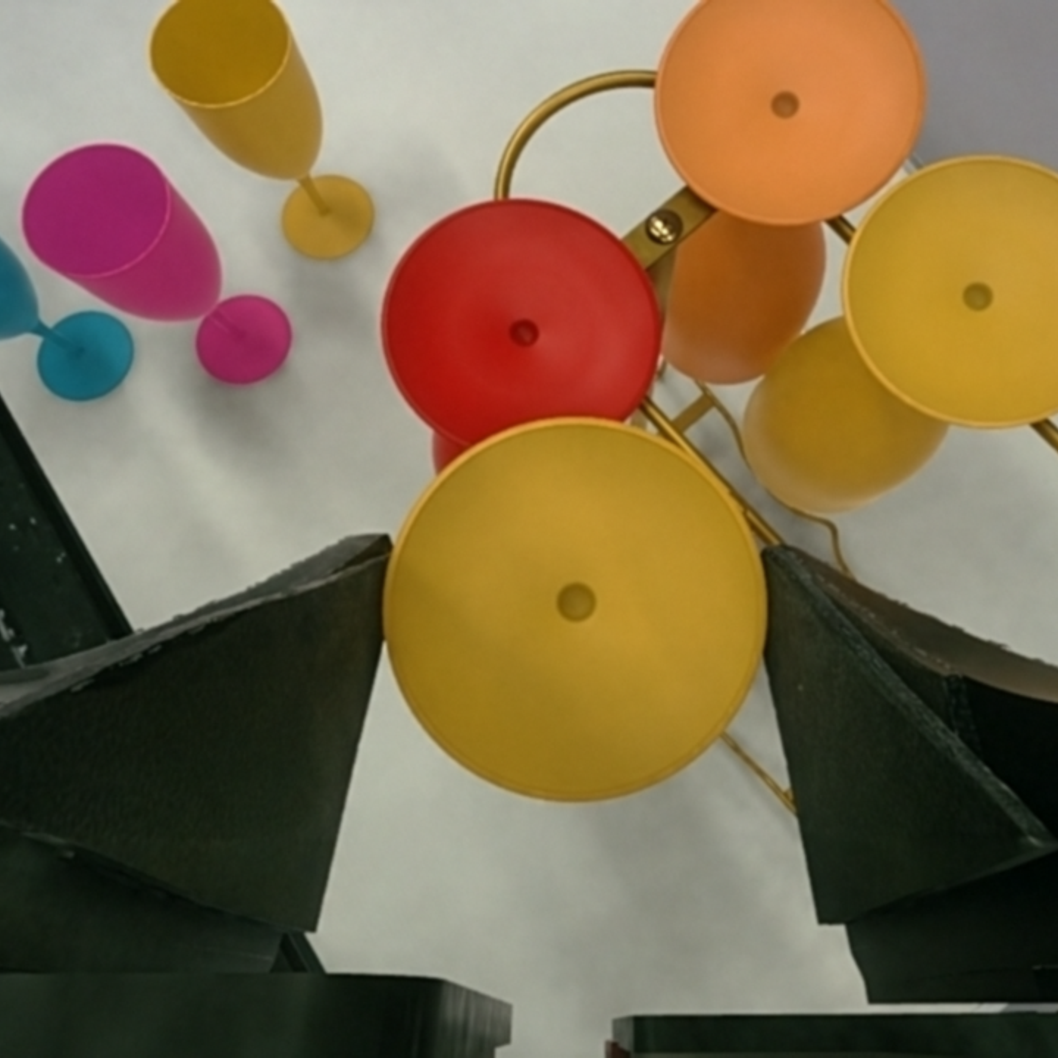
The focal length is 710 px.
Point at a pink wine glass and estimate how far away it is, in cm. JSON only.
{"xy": [146, 266], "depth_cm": 39.3}
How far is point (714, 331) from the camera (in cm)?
29.9
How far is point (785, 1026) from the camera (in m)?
0.067
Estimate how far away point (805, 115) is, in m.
0.202
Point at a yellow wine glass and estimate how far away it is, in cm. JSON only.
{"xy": [516, 628], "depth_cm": 14.1}
